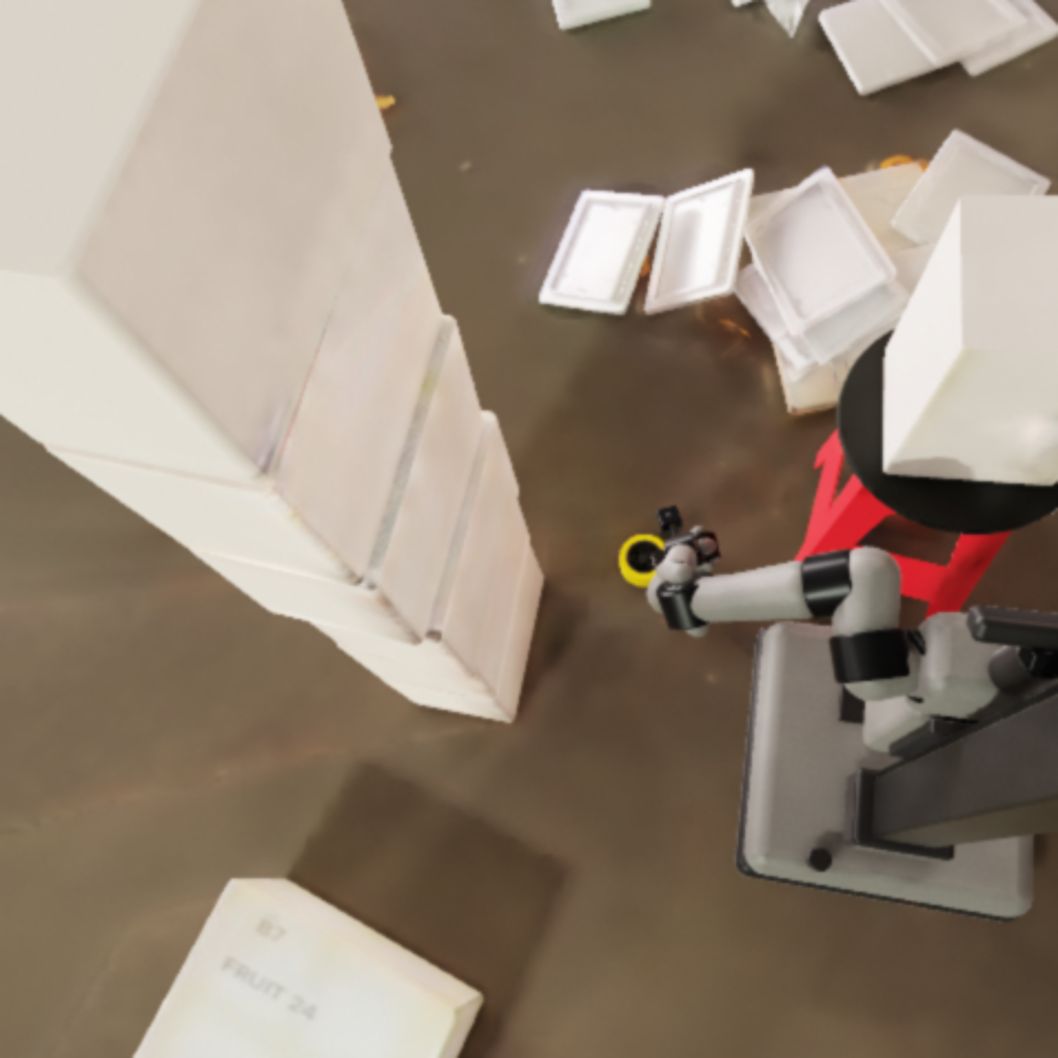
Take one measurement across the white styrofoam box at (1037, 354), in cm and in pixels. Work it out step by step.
Actual span ~ 41.0 cm
Opposite edges: (1034, 483), (1041, 195)
Apparent span = sqrt((1041 - 1034)**2 + (483 - 195)**2) = 288 px
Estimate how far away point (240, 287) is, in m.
0.59
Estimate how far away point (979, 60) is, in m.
2.23
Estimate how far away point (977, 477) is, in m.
1.33
